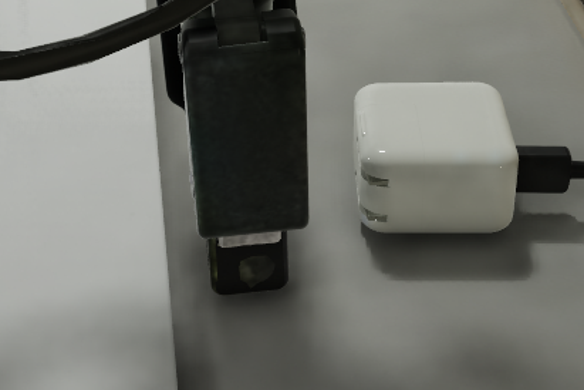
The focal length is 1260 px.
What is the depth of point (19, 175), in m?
0.397
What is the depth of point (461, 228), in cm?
36.7
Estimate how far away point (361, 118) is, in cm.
37.7
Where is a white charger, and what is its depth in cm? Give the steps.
Position in the image: (444, 151)
Opposite edges: (354, 157), (518, 157)
Size in pixels = 518 − 354 = 164 px
Physical size ≈ 4.7 cm
Distance = focal length × physical size ÷ size in pixels = 1260 × 4.7 ÷ 164 = 36.1 cm
